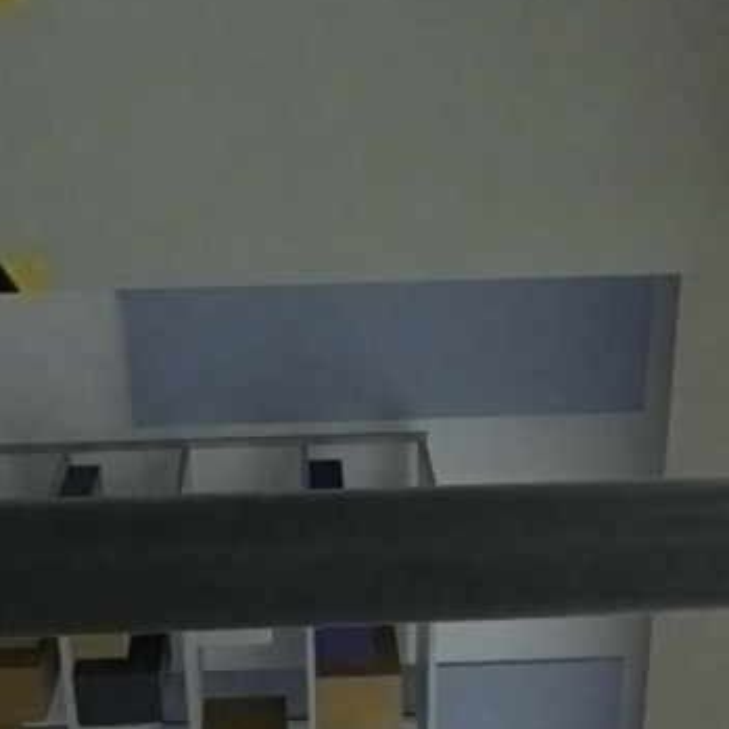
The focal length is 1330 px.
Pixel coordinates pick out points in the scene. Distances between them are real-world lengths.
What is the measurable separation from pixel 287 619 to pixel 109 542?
24 mm

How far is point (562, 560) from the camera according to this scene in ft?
0.546

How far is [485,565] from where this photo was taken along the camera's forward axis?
166 millimetres

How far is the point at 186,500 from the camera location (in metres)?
0.171

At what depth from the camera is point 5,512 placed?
6.60 inches

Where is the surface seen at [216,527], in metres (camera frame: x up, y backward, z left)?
(-0.021, -0.166, 0.019)

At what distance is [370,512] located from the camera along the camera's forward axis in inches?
6.62

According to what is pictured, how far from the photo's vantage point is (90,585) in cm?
16.3

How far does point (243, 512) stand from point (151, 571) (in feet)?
0.045

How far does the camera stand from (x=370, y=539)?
0.166 m

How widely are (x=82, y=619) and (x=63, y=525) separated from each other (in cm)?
1.2

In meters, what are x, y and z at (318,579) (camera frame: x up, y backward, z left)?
(-0.027, -0.165, 0.006)

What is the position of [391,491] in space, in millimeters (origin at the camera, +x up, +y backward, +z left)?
(-17, -172, -3)

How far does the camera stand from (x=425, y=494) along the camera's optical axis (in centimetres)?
17.2

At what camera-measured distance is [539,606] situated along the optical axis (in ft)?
0.555

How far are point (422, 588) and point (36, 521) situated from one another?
0.162ft
